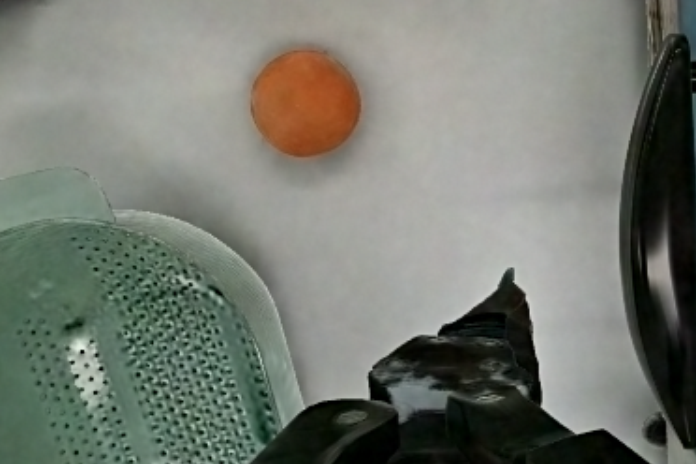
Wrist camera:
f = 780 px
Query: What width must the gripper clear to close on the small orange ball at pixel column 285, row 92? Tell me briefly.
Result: Maybe 58 millimeters.
